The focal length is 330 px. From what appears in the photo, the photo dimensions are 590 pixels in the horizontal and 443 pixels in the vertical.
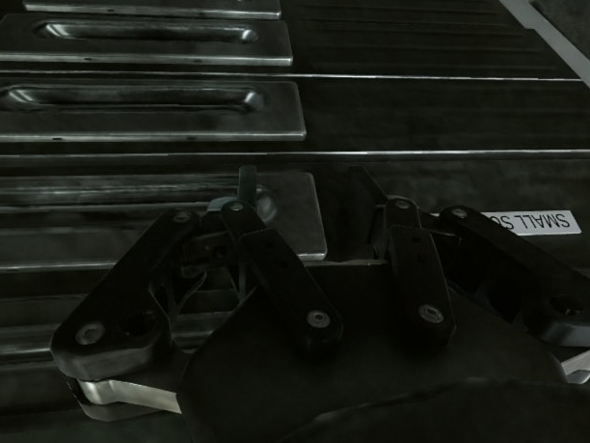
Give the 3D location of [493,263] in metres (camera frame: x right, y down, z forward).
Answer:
(0.063, 0.013, 0.109)

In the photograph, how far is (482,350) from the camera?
0.076 m

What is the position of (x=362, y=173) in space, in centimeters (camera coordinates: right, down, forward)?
(3.1, -2.2, 15.3)

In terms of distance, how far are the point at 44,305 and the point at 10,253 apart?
32 millimetres

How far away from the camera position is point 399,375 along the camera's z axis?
6.9 centimetres

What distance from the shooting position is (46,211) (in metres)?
0.159

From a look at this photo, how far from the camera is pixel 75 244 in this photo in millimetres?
139

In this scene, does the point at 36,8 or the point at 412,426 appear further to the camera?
the point at 36,8

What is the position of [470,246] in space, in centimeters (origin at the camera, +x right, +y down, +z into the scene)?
(6.6, 0.9, 12.9)

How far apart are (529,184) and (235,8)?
249 millimetres

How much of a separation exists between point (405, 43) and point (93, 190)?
24.8cm

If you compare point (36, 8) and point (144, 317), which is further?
point (36, 8)

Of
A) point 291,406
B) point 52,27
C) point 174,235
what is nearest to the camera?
point 291,406

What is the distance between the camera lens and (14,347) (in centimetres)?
11.0

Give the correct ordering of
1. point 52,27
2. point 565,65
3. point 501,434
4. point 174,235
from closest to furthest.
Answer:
point 501,434
point 174,235
point 52,27
point 565,65

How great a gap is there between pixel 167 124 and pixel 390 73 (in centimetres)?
16.0

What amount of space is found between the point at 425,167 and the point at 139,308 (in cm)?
17.3

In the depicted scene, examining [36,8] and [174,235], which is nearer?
[174,235]

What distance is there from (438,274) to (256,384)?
0.052m

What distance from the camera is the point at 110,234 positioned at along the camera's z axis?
14.3cm

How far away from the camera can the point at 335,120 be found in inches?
8.15

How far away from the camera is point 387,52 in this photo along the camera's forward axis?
0.840 ft

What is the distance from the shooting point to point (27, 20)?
21.9 cm
